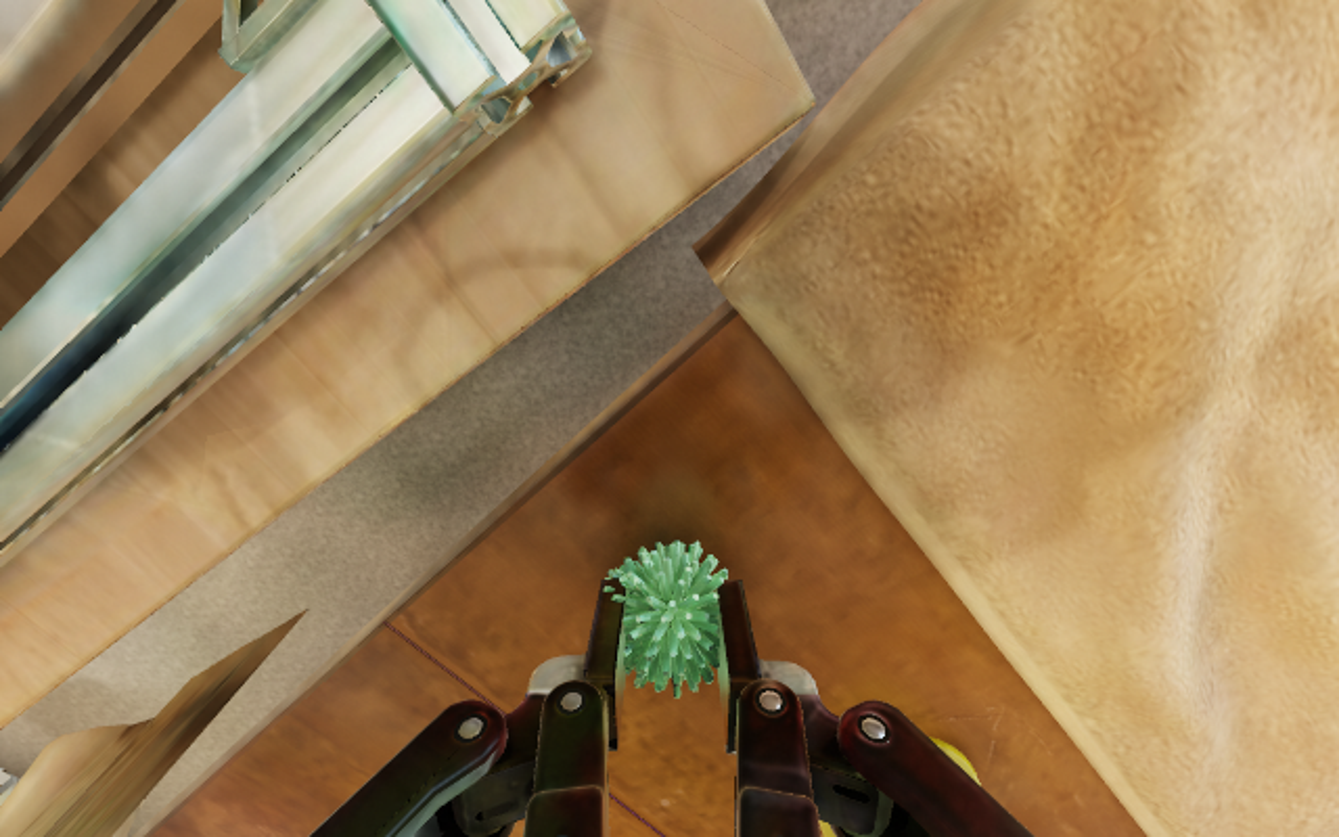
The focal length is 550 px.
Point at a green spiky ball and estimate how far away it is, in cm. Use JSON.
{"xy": [676, 628], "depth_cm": 13.5}
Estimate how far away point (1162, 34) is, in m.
0.11
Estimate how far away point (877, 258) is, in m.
0.13
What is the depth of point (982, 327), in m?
0.14
